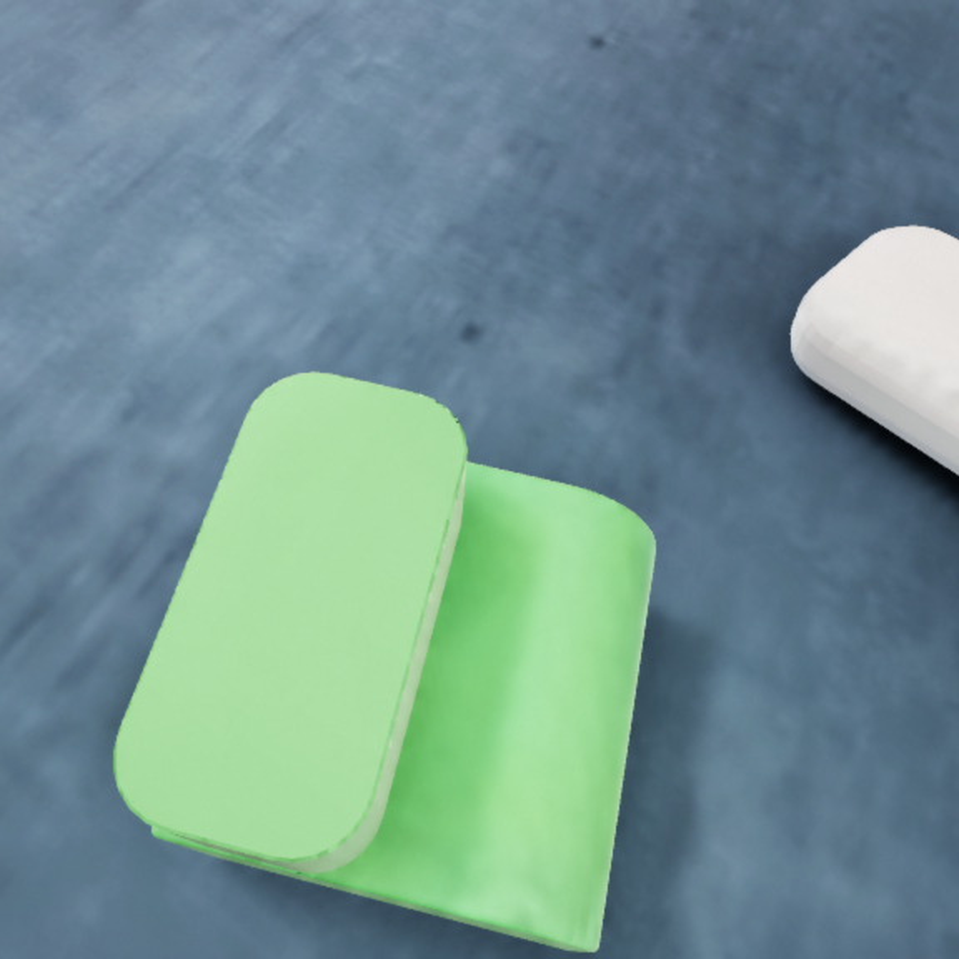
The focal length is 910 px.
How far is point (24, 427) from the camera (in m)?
0.186
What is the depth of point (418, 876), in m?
0.116
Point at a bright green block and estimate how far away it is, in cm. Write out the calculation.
Location: (397, 618)
Edges: (344, 890), (465, 437)
Span in the image = √((465 − 344)² + (890 − 437)²) = 469 px
True span ≈ 5.9 cm
Depth = focal length × true span / span in the image = 910 × 5.9 / 469 = 11.4 cm
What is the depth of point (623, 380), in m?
0.195
